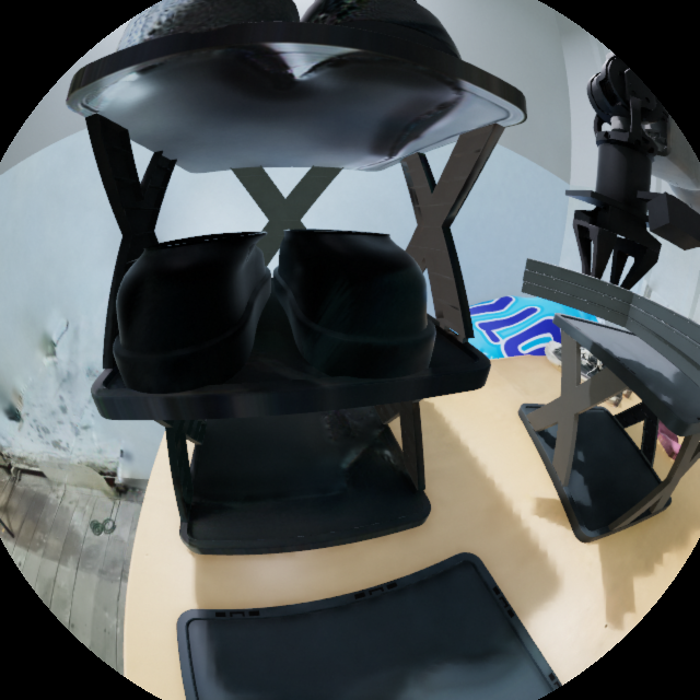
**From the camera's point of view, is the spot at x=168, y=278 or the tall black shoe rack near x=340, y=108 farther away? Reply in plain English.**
The tall black shoe rack near x=340, y=108 is the farther one.

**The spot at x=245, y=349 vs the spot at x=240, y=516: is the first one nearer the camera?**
yes

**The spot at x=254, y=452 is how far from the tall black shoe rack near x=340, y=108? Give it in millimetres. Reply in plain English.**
Straight line: 335 mm.

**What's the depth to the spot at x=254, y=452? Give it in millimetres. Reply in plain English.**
About 291 mm.

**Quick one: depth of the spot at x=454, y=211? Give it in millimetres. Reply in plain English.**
178 mm, roughly.

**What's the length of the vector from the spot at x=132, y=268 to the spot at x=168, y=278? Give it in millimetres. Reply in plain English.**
Straight line: 34 mm.

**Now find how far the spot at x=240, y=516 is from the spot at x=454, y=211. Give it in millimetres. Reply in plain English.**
Roughly 323 mm.

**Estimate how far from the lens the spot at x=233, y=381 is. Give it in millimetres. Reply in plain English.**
Depth: 131 mm.

